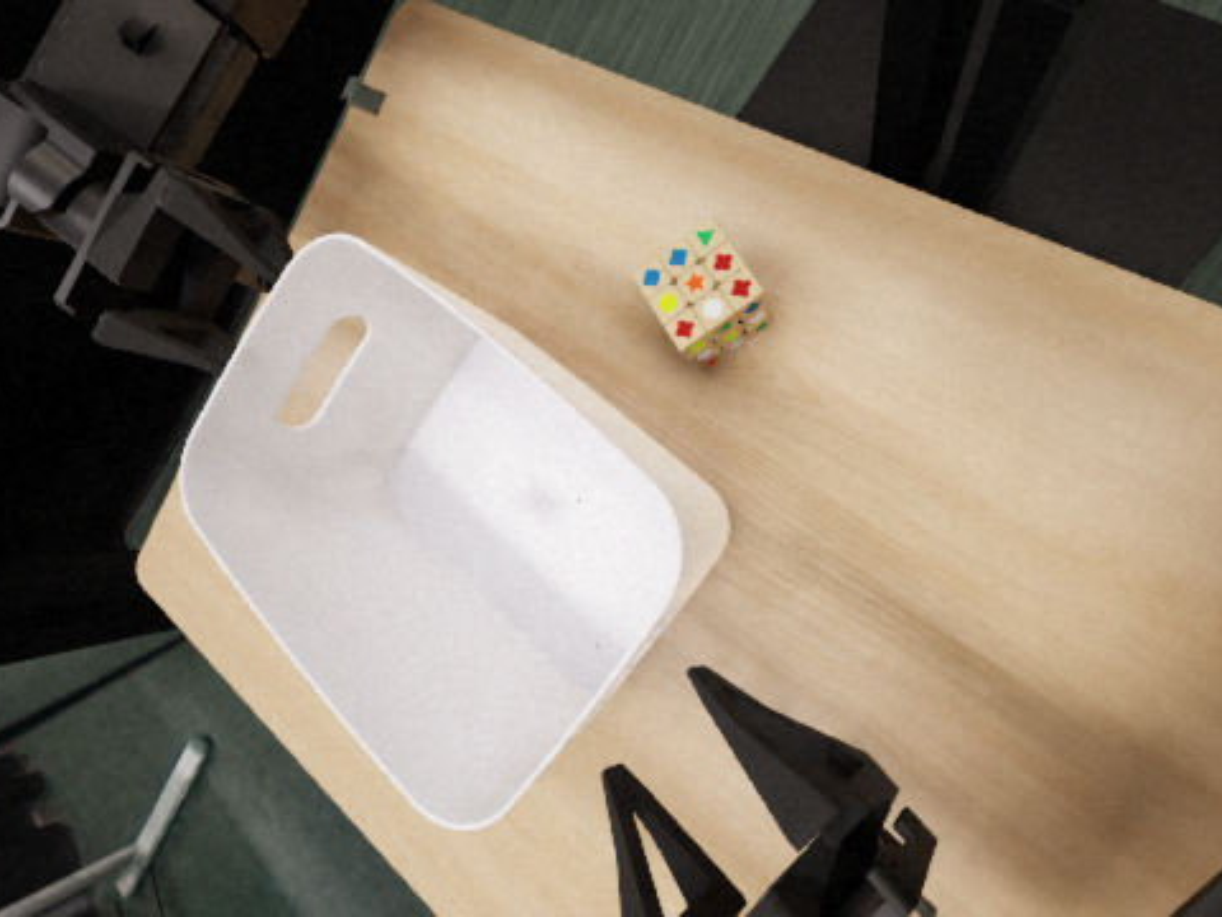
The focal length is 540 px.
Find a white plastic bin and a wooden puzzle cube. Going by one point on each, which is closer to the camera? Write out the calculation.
White plastic bin: at (451, 538), depth: about 40.8 cm
Wooden puzzle cube: at (691, 273), depth: about 30.8 cm
Depths: 30.8 < 40.8
Answer: wooden puzzle cube
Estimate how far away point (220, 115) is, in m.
0.396
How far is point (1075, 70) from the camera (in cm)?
67.5
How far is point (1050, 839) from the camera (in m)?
0.287
